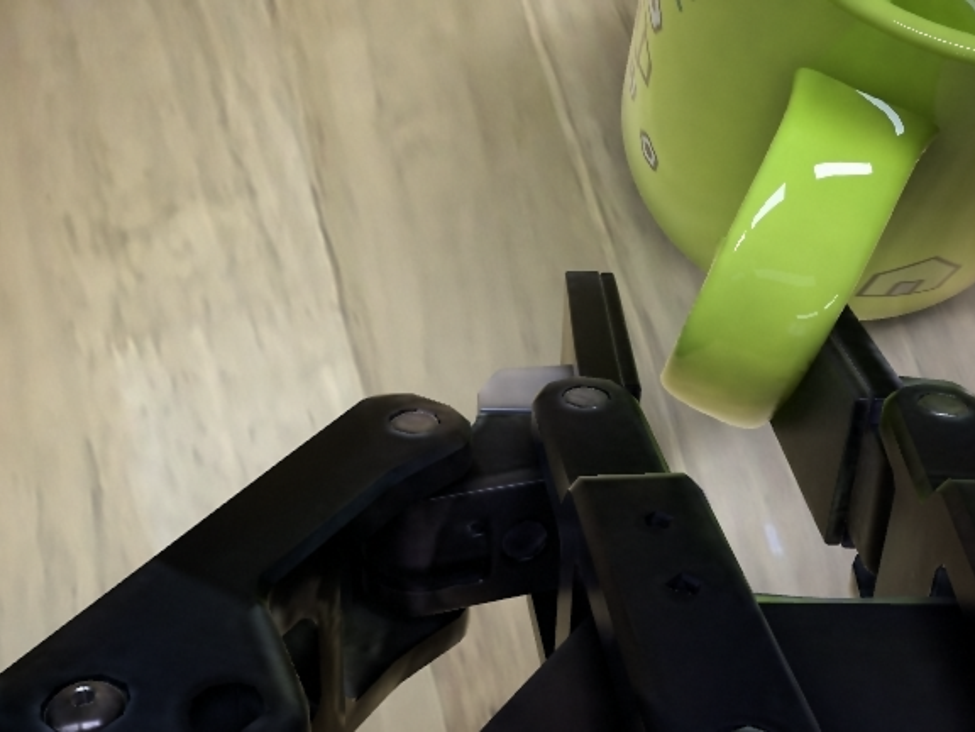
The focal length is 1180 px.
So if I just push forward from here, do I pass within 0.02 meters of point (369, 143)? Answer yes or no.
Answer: no
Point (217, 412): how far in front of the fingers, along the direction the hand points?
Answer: approx. 0.037 meters
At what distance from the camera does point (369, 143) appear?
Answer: approx. 0.236 meters
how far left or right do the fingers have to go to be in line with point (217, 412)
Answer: 0.081 meters to the left
